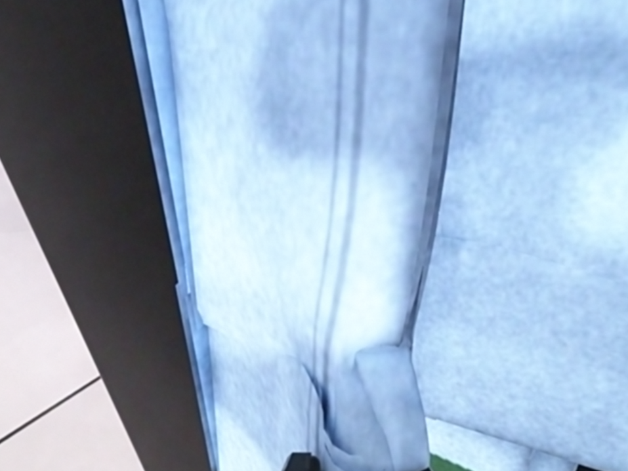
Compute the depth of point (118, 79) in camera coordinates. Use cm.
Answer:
22.4 cm
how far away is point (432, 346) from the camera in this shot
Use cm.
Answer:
15.0 cm
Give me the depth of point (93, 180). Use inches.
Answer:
10.7 in
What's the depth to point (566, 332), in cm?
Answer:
12.5 cm
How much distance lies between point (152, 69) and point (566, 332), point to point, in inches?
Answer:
5.2 in
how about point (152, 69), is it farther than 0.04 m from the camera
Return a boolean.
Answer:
true
